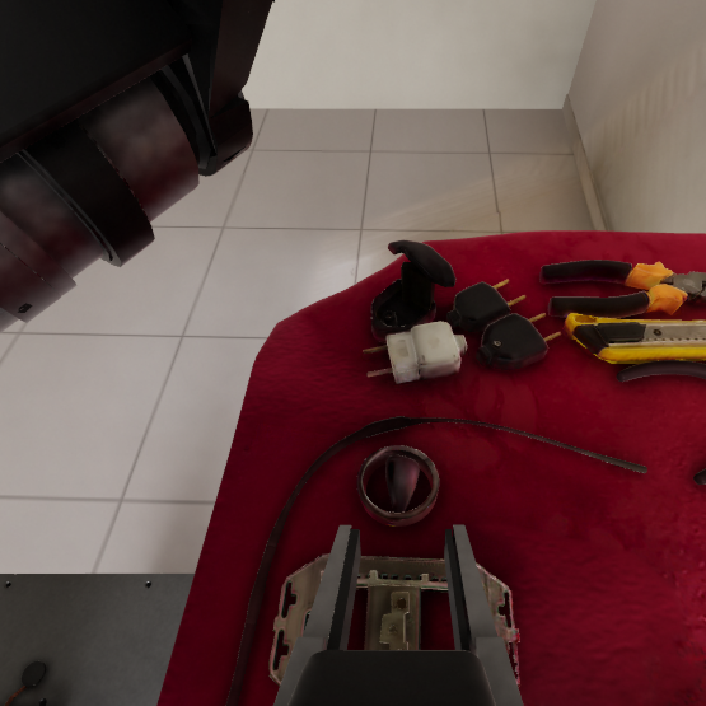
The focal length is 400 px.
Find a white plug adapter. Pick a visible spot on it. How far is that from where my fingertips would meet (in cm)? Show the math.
Where the fingertips would meet: at (402, 543), depth ≈ 14.0 cm
White plug adapter: at (425, 345), depth ≈ 26.0 cm
Ahead = object depth - fingertip depth = 26.0 - 14.0 = 12.0 cm
Right of the fingertips ≈ 1.4 cm
Down from the fingertips ≈ -8.7 cm
Total distance = √(ahead² + right² + down²) = √(12.0² + 1.4² + (-8.7)²) = 14.9 cm
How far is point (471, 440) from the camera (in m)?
0.247
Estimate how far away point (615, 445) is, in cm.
24.5
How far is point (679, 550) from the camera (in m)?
0.215
